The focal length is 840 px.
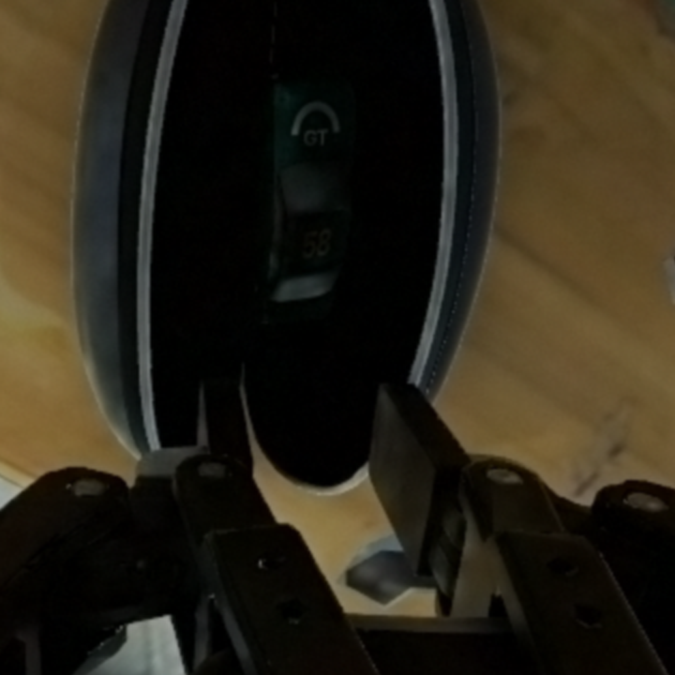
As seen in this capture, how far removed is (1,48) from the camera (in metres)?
0.227

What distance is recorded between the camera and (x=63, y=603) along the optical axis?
113 mm

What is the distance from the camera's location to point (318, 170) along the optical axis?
0.231 m

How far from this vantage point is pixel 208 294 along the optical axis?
0.266 meters

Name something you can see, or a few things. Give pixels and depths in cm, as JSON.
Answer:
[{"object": "green toy car", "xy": [292, 148], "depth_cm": 22.6}]

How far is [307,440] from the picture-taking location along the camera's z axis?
0.903 feet

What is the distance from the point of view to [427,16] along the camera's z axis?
22.7cm

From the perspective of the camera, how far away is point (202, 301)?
267 mm

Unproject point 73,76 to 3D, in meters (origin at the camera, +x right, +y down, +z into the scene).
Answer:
(-0.076, -0.074, 0.233)

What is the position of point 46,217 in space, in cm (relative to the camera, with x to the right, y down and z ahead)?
(-9.2, -3.8, 25.1)

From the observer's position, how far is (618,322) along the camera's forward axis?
0.940ft
